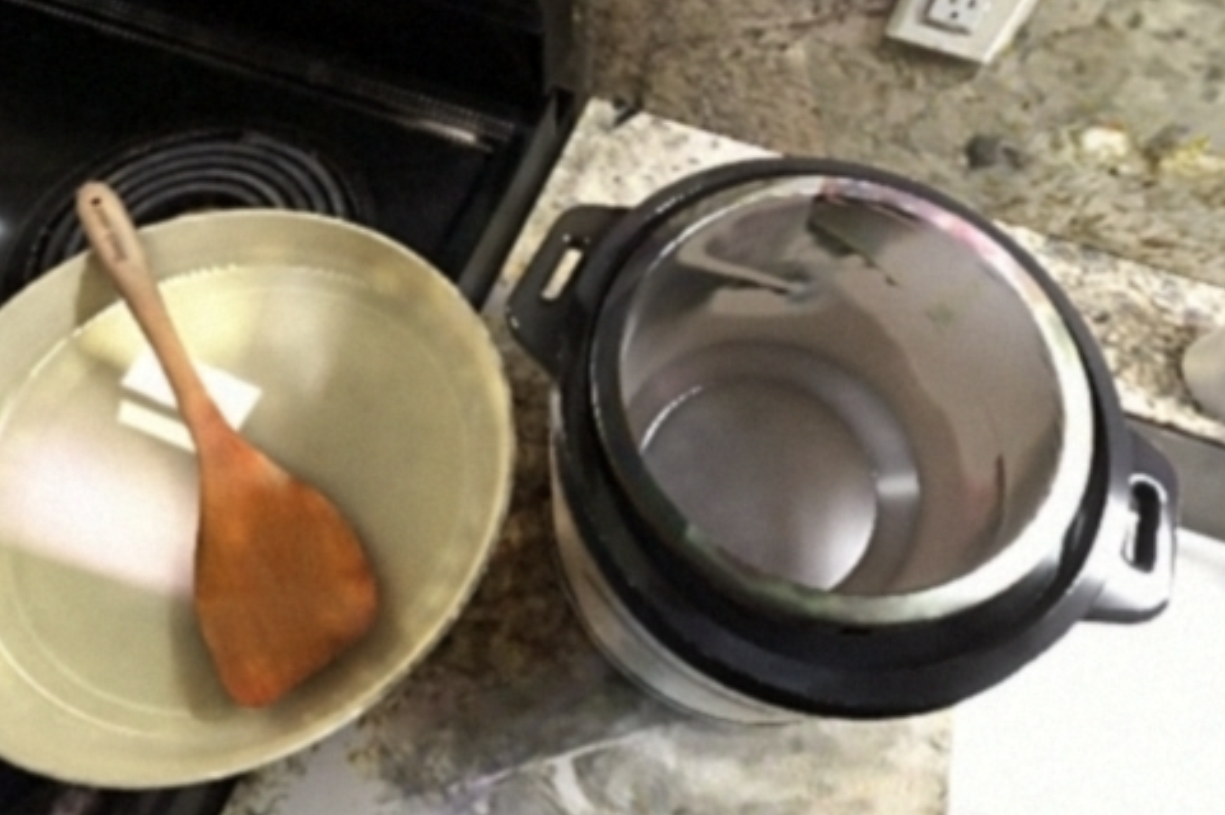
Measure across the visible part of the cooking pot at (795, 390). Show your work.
True size ≈ 19.7 cm
Edges: (663, 224), (1019, 580)
Size in pixels = √((1019 - 663)² + (580 - 224)²) = 503 px
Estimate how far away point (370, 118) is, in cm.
56.4
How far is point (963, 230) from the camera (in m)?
0.353
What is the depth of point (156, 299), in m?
0.403
